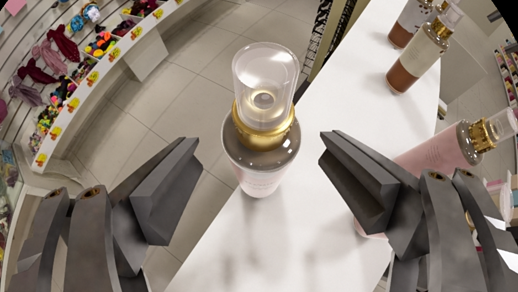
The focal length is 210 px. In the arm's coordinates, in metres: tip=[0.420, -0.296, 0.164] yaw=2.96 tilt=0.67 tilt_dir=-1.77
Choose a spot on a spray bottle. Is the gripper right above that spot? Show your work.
Spray bottle: at (419, 63)
Spot straight below the gripper: (257, 179)
Offset right in the image ≈ 0.210 m
Offset up in the image ≈ 0.120 m
Image right, in the arm's axes = (cos(yaw), sin(yaw)) = (cos(2.96), sin(2.96)) = (-0.984, 0.181)
Image up, in the arm's axes = (-sin(yaw), cos(yaw)) = (-0.181, -0.984)
Move = offset right × image right + offset up × image up = 0.210 × (-0.984, 0.181) + 0.120 × (-0.181, -0.984) = (-0.228, -0.080) m
Goal = tip + move = (0.420, -0.296) + (-0.228, -0.080) = (0.192, -0.376) m
Length of the move = √((-0.228)² + (-0.080)²) = 0.242 m
Lined up (within 0.02 m)? 0.242 ≥ 0.02, so no
